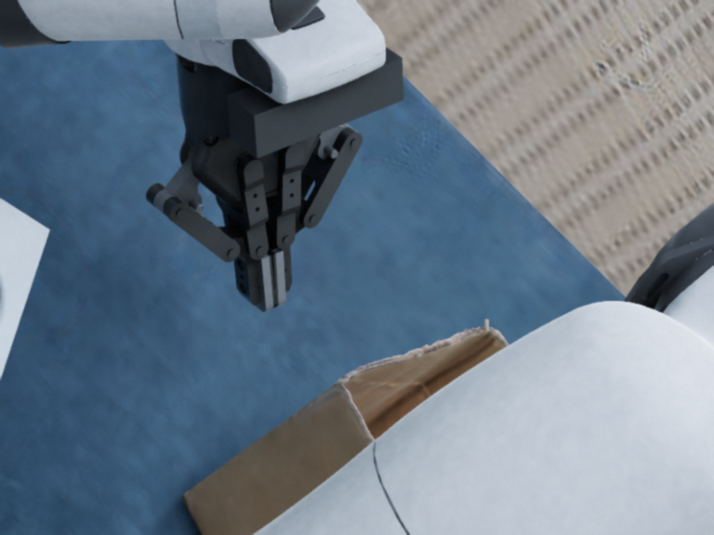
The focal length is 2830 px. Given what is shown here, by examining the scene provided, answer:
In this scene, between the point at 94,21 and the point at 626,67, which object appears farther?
the point at 626,67

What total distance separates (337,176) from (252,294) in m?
0.081

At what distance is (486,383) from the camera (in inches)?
37.23

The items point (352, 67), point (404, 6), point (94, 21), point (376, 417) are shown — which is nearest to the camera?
point (94, 21)

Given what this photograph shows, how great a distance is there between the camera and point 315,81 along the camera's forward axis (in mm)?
1397

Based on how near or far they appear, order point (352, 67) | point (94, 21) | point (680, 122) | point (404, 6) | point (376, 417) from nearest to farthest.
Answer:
point (94, 21) < point (352, 67) < point (376, 417) < point (680, 122) < point (404, 6)

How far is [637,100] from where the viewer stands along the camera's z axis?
228.9 cm

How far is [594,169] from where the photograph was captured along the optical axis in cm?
233.1

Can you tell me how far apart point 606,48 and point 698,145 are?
0.369 feet

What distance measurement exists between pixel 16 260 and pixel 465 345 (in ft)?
0.878

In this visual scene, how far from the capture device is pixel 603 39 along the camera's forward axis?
90.37 inches

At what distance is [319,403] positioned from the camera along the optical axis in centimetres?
149.5

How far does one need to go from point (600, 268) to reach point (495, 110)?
0.162m

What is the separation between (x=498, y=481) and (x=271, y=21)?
17.58 inches

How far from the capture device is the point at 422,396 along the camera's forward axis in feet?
5.331

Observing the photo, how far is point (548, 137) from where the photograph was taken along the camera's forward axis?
7.721 feet

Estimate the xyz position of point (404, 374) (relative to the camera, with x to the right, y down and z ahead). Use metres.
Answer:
(0.026, 0.059, 1.558)

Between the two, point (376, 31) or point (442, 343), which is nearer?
point (376, 31)

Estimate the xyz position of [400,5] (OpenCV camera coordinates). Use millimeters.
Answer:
(37, -225, 2425)

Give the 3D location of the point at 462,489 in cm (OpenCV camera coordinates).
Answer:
(3.5, 7.3, 92.7)

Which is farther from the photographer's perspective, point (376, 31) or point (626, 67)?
point (626, 67)

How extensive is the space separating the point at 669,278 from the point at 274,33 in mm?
374

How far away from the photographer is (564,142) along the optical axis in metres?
2.344
